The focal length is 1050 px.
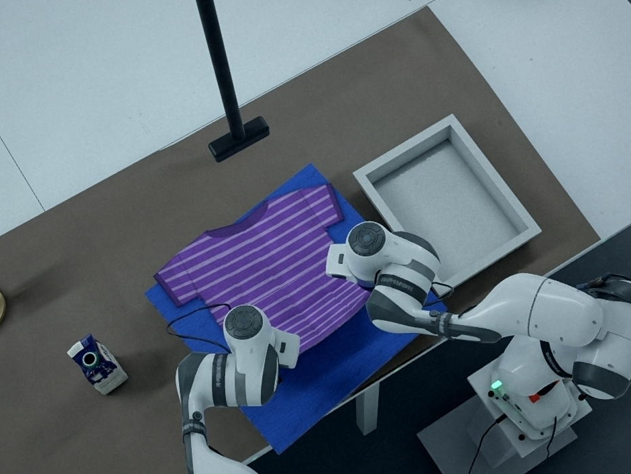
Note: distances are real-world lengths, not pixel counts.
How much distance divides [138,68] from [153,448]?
0.99 meters

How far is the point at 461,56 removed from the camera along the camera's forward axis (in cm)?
272.5

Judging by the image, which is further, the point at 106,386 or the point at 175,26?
the point at 175,26

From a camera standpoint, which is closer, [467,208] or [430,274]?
[430,274]

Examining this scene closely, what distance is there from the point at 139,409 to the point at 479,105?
3.711 ft

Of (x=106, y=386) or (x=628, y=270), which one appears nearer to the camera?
(x=106, y=386)

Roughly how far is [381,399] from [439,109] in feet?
3.16

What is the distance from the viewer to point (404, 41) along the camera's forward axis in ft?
9.02

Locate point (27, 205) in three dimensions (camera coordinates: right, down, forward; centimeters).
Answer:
(-71.4, -7.7, 262.8)

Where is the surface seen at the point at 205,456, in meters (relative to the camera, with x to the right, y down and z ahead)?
(-0.188, 0.375, 1.806)

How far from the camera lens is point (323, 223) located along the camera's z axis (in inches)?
96.86

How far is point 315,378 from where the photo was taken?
2.33 metres

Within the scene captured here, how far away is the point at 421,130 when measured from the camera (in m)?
2.65

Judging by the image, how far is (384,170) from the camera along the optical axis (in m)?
2.58

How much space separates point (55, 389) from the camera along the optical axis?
2.46 metres

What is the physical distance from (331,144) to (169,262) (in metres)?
0.52

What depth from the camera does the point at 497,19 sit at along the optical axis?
9.065ft
